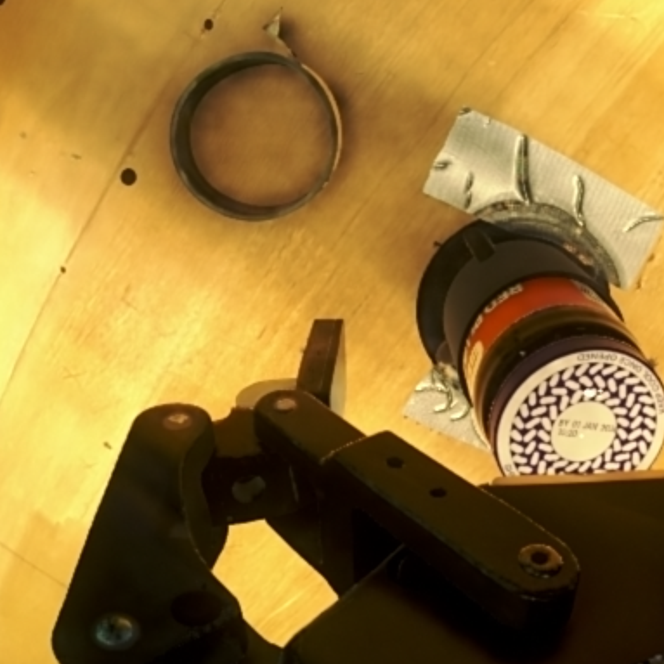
The camera is separated from the black holder at (494, 252) by 31.4 cm.
In reality, the tape roll at (179, 143) is 8.3 cm wide.
The camera's distance to the tape roll at (179, 143) comes out to 30.7 cm.
